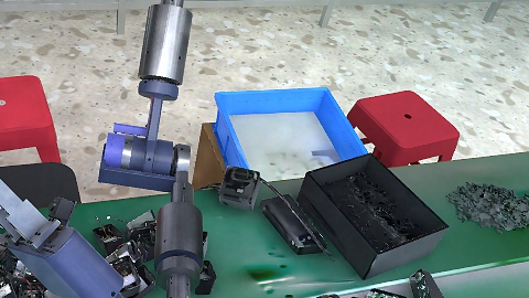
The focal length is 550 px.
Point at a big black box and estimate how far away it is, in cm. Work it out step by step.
Pixel: (360, 223)
Endpoints: (332, 164), (412, 261)
Size in the image = sqrt((412 - 332)^2 + (261 - 164)^2) = 126 px
True size ≈ 24.6 cm
Depth = focal length * true size / size in the image = 550 * 24.6 / 126 = 107.4 cm
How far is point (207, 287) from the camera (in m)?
0.972
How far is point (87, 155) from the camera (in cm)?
230.2
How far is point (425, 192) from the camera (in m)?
1.256
